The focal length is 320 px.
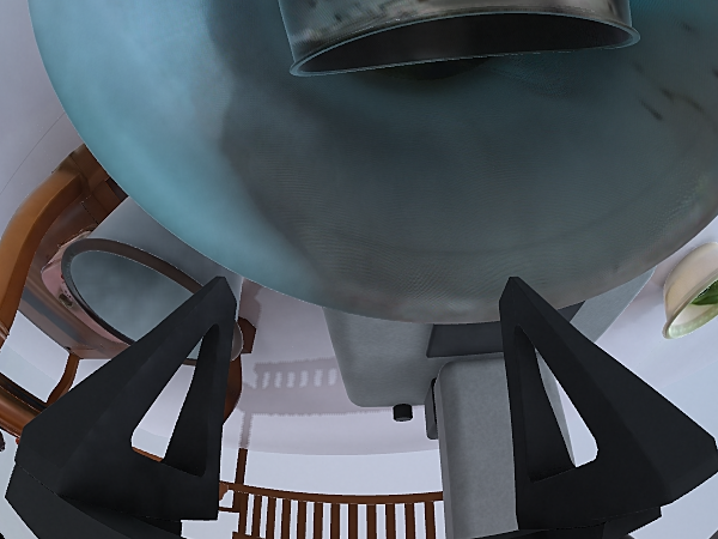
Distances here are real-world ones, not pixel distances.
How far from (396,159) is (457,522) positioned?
383 mm

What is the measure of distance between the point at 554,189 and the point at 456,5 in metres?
0.150

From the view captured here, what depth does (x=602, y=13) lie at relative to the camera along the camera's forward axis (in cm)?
8.3

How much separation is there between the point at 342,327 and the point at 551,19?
1.354 ft

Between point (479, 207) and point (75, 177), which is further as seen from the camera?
point (75, 177)

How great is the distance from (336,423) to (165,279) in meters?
1.388

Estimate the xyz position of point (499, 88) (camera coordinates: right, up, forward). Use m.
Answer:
(0.153, 0.198, 0.293)

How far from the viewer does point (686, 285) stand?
0.518 meters

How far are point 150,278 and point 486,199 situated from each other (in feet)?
1.252

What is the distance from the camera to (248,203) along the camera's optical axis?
154 mm

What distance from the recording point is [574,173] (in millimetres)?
188

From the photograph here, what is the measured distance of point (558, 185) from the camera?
193 millimetres

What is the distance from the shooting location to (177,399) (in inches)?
57.74

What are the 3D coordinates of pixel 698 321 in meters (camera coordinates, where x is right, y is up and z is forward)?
(1.057, -0.190, 0.609)

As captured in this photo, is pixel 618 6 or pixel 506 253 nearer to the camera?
pixel 618 6

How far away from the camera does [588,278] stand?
0.495ft

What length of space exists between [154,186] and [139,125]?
0.028 metres

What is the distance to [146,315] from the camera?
0.332 metres

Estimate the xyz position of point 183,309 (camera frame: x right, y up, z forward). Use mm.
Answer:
(-47, -11, 78)

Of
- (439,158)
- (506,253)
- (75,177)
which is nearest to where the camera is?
(506,253)

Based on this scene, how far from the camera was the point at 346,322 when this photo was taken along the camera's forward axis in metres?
0.381

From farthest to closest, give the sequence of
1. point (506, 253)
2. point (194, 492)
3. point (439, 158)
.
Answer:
point (439, 158), point (506, 253), point (194, 492)
